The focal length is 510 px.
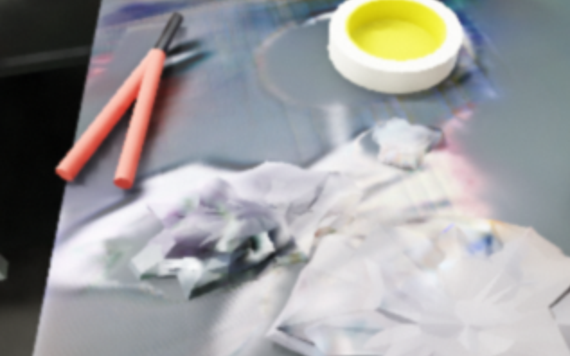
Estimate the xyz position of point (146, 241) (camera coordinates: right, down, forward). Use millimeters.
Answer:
(-81, 38, 301)

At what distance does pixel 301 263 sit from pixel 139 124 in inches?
5.72

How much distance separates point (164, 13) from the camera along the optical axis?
434 millimetres

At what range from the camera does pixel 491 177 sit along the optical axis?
1.054 feet

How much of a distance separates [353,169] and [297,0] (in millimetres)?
187

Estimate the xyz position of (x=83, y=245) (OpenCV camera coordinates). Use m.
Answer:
(-0.118, 0.040, 0.301)

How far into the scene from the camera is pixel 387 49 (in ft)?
1.298

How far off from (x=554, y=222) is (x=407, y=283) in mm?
109

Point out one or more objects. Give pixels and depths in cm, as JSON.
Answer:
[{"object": "red-handled pliers", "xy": [126, 169], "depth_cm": 31.9}, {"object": "white tape roll", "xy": [391, 51], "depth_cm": 39.4}]

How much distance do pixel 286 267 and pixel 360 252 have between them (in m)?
0.043

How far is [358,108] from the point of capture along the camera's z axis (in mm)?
360

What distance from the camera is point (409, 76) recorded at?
1.167 ft

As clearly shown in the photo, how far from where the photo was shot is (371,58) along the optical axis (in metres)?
0.362

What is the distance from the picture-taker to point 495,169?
1.065 ft

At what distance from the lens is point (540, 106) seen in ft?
1.168
